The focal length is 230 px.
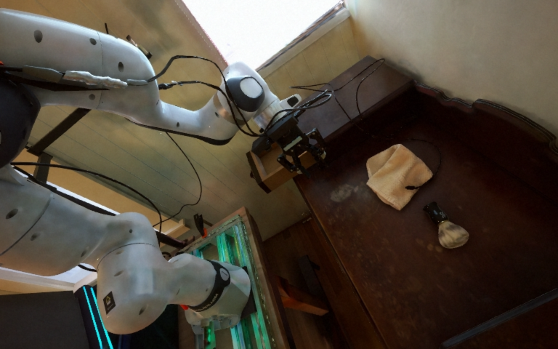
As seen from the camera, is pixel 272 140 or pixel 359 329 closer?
pixel 272 140

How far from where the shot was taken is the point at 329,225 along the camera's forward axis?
2.278 ft

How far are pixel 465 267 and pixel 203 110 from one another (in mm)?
671

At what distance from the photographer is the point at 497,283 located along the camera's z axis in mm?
466

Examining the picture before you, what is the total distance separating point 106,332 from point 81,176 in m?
0.657

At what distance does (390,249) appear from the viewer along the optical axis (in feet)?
1.921

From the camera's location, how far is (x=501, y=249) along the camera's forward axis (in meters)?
0.489

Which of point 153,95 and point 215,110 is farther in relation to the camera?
point 215,110

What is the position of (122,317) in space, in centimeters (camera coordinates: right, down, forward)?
(-24.3, 22.2, 36.3)

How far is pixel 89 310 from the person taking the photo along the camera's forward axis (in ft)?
2.215

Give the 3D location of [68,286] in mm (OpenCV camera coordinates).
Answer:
(-1342, 716, 1491)

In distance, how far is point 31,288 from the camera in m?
1.370

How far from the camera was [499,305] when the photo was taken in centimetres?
44.8

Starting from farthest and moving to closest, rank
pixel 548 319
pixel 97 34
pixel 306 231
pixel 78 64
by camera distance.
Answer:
pixel 306 231
pixel 548 319
pixel 97 34
pixel 78 64

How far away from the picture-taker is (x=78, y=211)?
1.185 ft

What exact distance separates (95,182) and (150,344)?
0.719m

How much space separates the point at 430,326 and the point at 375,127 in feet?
1.794
